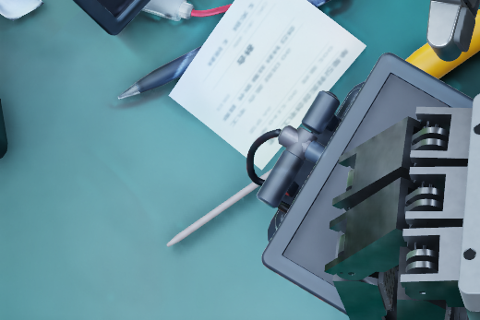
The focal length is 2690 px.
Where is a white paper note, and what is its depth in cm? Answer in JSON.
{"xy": [272, 77], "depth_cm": 141.7}
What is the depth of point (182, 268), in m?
1.404
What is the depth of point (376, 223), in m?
1.146
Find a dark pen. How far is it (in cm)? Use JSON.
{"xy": [154, 78], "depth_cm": 142.3}
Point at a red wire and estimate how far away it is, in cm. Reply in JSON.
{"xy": [161, 7], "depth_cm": 143.2}
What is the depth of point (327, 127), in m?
1.288
